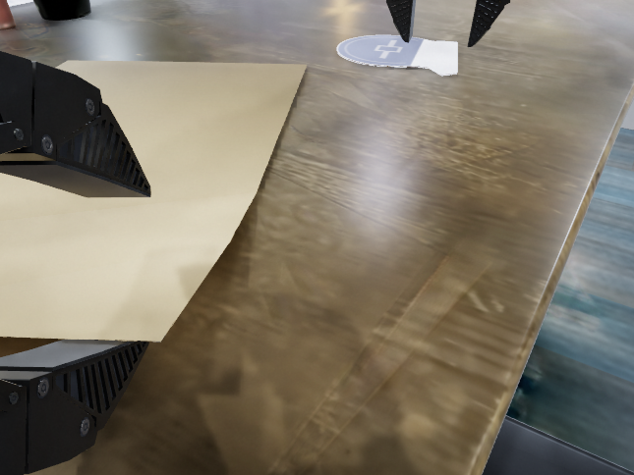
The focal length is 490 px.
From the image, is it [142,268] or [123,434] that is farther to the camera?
[142,268]

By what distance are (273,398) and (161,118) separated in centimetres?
27.4

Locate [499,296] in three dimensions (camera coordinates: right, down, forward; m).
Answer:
(0.086, 0.028, 0.232)

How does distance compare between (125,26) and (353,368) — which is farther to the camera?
(125,26)

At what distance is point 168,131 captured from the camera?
36.8 centimetres

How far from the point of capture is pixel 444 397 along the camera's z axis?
188mm

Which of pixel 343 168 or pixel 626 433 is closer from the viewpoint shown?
pixel 343 168

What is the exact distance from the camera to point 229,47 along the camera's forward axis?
21.44 inches

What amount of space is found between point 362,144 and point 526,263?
5.98 inches

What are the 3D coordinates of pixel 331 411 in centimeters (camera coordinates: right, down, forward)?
(0.5, 6.6, 18.3)

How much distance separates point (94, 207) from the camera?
286 mm

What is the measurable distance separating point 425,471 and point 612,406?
3.499 feet

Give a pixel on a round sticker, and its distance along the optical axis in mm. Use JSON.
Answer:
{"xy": [445, 59], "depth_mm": 497}

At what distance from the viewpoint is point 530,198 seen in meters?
0.30

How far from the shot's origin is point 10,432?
0.12m

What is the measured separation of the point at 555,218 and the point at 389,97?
0.20 m

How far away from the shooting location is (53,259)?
236 millimetres

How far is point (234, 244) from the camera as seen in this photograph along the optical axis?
0.27m
